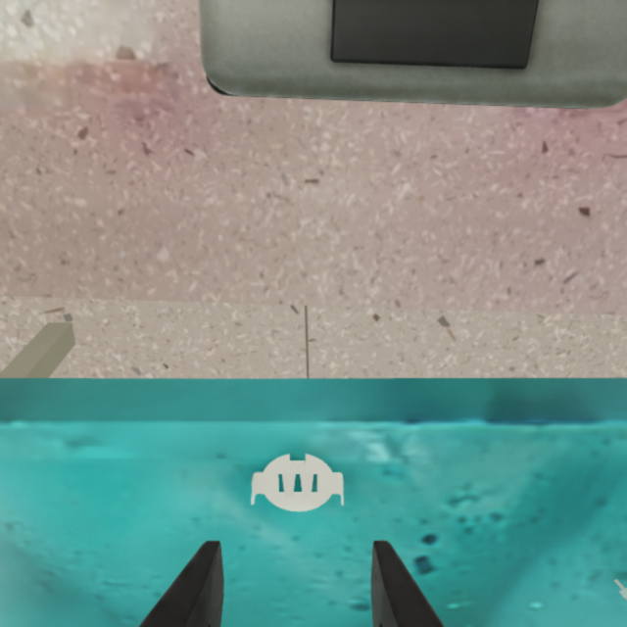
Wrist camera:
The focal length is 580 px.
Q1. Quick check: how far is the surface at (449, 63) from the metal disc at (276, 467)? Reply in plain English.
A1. The distance separating the surface at (449, 63) and the metal disc at (276, 467) is roughly 549 millimeters.

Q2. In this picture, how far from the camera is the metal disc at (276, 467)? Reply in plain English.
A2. The distance between the camera and the metal disc at (276, 467) comes out to 138 millimeters.

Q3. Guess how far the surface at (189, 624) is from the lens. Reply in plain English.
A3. In camera coordinates, the surface at (189, 624) has a depth of 91 millimeters.

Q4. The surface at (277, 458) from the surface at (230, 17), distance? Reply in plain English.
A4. distance from the surface at (277, 458) to the surface at (230, 17) is roughly 547 millimeters

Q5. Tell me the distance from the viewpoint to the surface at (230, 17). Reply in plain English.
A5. In camera coordinates, the surface at (230, 17) has a depth of 571 millimeters.

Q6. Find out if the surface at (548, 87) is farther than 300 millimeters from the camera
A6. Yes.

